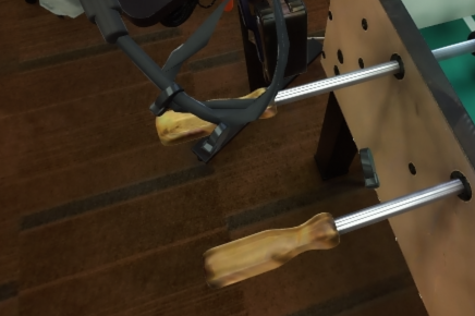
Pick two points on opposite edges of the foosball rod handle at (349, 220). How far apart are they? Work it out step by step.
True span ≈ 25.6 cm
Edges: (203, 272), (461, 182)
Span in pixels = √((461 - 203)² + (272 - 182)²) = 273 px
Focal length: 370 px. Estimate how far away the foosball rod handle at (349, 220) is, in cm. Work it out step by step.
Distance = focal length × true span / span in pixels = 370 × 25.6 / 273 = 34.7 cm
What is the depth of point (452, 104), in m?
0.372
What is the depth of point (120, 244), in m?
1.097
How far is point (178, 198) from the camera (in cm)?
116.0
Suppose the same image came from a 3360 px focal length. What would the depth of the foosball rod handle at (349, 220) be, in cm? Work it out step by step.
Distance = focal length × true span / span in pixels = 3360 × 25.6 / 273 = 315.1 cm
